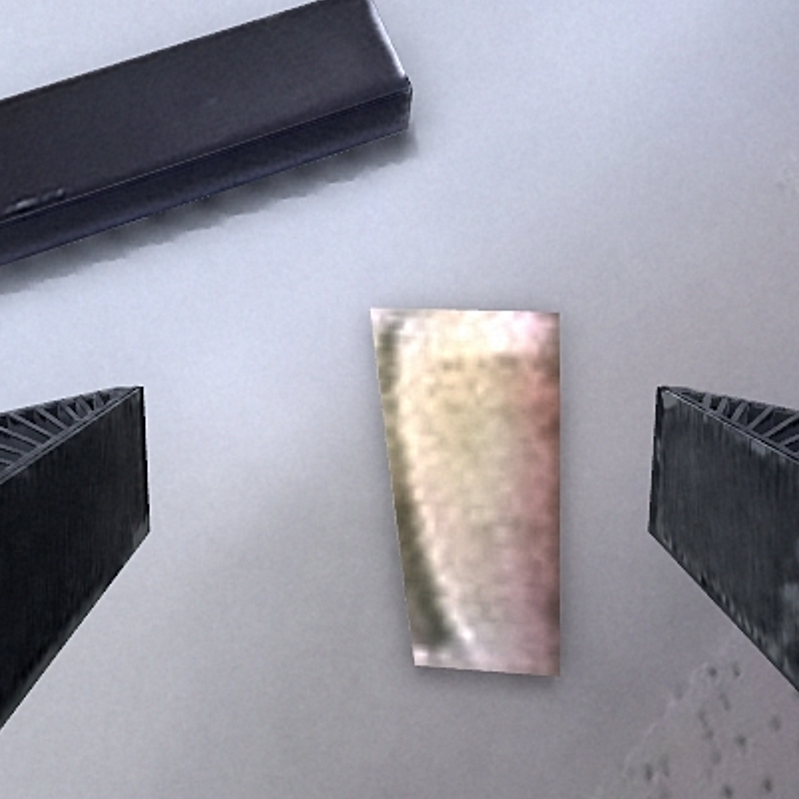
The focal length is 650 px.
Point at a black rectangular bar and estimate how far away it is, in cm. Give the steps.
Pixel: (264, 114)
Edges: (122, 62), (168, 208)
Size in pixels = √((168 - 122)² + (208 - 62)²) = 153 px
Physical size ≈ 4.5 cm
Distance from the camera = focal length · physical size / size in pixels = 650 · 4.5 / 153 = 19.1 cm
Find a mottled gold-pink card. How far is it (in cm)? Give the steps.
Pixel: (503, 560)
Edges: (465, 310), (465, 668)
Size in pixels = 668 - 310 = 358 px
Physical size ≈ 10.1 cm
Distance from the camera = focal length · physical size / size in pixels = 650 · 10.1 / 358 = 18.3 cm
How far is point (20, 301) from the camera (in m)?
0.203
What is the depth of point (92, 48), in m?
0.225
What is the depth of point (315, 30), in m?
0.201
